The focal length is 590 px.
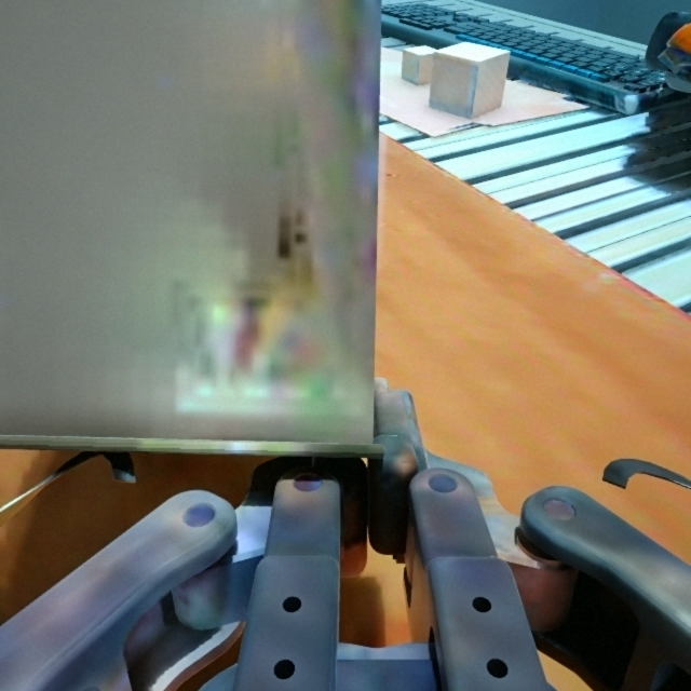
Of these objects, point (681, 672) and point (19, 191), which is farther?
point (19, 191)

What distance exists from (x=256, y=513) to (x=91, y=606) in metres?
0.03

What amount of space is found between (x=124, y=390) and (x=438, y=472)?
0.06 metres

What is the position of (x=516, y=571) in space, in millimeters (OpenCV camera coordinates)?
(29, 39, 101)

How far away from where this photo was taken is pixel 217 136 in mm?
118

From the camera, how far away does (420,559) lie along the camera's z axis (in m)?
0.09

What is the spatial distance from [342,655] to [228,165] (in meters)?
0.09

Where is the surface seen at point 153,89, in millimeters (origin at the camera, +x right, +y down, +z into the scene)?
(-39, -52, 118)

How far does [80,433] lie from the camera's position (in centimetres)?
11.7

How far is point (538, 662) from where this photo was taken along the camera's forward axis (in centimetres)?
7.1

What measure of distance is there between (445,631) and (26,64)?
12.9 cm

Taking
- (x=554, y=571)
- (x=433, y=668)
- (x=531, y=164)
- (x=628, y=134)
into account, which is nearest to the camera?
(x=433, y=668)

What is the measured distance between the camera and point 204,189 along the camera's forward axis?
118mm

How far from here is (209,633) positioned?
103 mm

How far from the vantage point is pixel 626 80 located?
0.55 metres

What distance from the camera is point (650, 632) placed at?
0.280 feet

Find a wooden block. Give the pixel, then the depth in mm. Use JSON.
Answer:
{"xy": [462, 67], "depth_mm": 500}

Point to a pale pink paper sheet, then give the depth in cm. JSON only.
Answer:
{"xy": [539, 102], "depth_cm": 55.7}

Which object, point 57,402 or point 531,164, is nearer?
point 57,402
